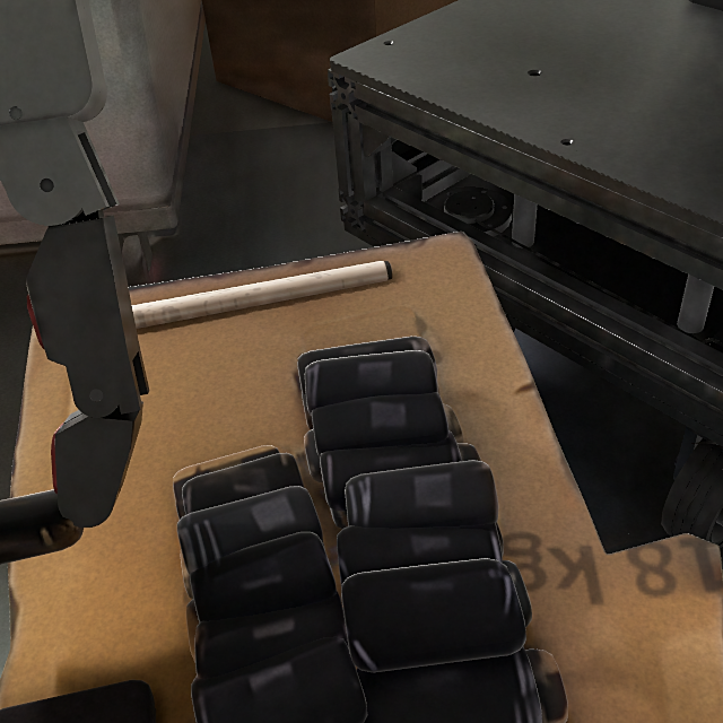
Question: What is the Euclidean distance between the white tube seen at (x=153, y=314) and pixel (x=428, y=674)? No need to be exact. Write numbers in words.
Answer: fourteen inches

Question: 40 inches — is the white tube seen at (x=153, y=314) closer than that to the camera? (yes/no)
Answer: yes

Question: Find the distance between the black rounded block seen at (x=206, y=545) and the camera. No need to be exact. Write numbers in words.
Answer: eighteen inches

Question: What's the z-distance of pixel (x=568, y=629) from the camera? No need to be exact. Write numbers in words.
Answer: eighteen inches

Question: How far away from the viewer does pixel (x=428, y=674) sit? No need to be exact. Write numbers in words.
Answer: sixteen inches

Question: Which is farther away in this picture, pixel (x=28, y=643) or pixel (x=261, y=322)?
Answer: pixel (x=261, y=322)

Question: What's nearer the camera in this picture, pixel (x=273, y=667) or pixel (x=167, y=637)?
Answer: pixel (x=273, y=667)

